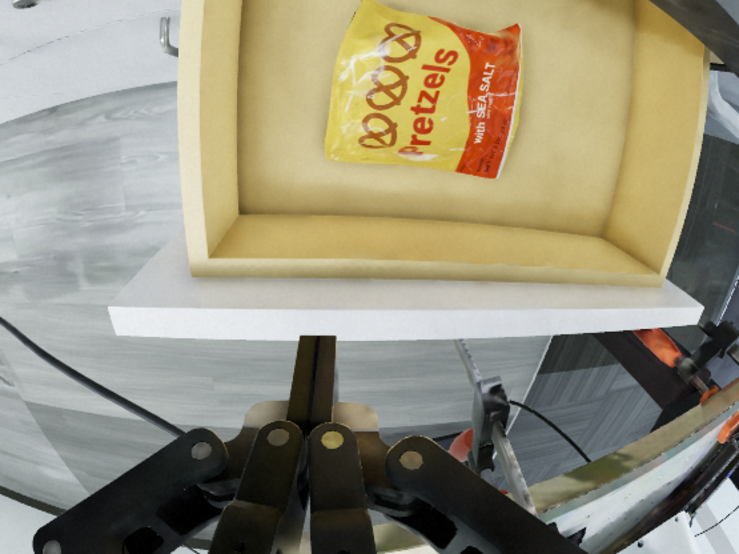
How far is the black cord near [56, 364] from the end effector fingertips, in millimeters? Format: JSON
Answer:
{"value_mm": 219}
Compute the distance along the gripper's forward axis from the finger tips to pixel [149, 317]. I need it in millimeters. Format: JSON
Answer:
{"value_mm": 33}
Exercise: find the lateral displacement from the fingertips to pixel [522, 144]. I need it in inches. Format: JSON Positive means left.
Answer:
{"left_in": -5.7}
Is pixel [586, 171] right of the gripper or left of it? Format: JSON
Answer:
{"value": "right"}
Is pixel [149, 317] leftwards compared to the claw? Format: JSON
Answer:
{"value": true}
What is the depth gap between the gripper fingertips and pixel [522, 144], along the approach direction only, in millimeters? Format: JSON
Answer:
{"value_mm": 172}
